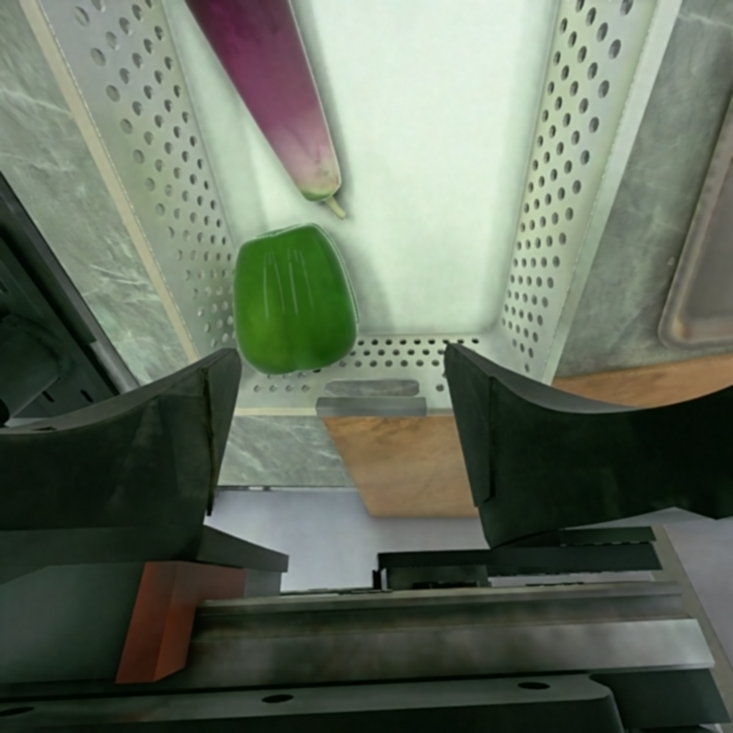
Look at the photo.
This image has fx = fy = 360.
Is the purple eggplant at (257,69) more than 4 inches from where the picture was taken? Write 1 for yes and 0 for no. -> 1
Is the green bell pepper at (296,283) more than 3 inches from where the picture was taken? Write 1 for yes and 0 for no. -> 1
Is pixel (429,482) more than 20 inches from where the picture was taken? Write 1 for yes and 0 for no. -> 0
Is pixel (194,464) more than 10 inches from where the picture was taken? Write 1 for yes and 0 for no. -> 0
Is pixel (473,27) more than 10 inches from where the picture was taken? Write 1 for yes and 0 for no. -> 0
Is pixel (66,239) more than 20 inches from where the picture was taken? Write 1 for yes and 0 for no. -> 0
